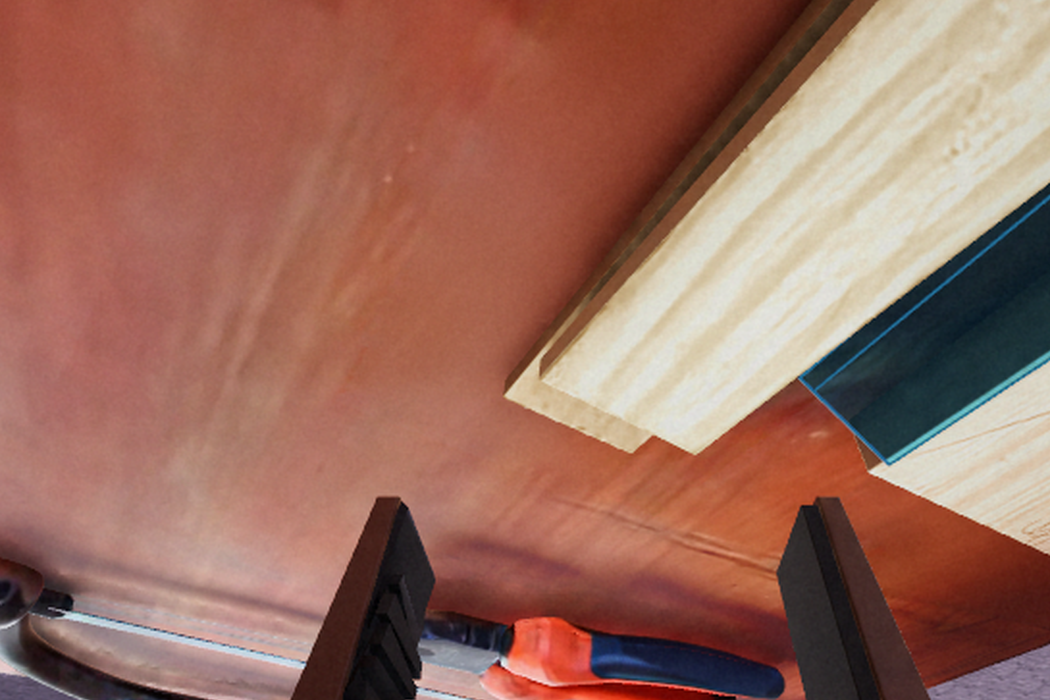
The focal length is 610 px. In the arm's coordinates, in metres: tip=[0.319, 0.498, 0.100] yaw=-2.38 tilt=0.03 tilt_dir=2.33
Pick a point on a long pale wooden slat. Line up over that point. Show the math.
Long pale wooden slat: at (898, 124)
Spot straight below the gripper: (605, 394)
Error right in the image: about 0.047 m
Error up in the image: about 0.071 m
Image right, in the arm's axes = (cos(yaw), sin(yaw)) = (cos(-2.38), sin(-2.38)) = (-0.724, -0.690)
Image up, in the arm's axes = (-sin(yaw), cos(yaw)) = (0.690, -0.724)
Move = error right * image right + error up * image up = 0.047 * (-0.724, -0.690) + 0.071 * (0.690, -0.724) = (0.015, -0.084) m
Goal = tip + move = (0.319, 0.498) + (0.015, -0.084) = (0.334, 0.414) m
Distance to move = sqrt(0.015^2 + (-0.084)^2) = 0.085 m
Already lined up (within 0.02 m)? 0.085 >= 0.02, so no
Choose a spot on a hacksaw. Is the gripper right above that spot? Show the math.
Hacksaw: at (22, 591)
Spot straight below the gripper: (605, 394)
Error right in the image: about -0.223 m
Error up in the image: about -0.115 m
Image right, in the arm's axes = (cos(yaw), sin(yaw)) = (cos(-2.38), sin(-2.38)) = (-0.724, -0.690)
Image up, in the arm's axes = (-sin(yaw), cos(yaw)) = (0.690, -0.724)
Move = error right * image right + error up * image up = -0.223 * (-0.724, -0.690) + (-0.115) * (0.690, -0.724) = (0.082, 0.237) m
Goal = tip + move = (0.319, 0.498) + (0.082, 0.237) = (0.401, 0.735) m
Distance to move = sqrt(0.082^2 + 0.237^2) = 0.251 m
Lined up (within 0.02 m)? 0.251 >= 0.02, so no
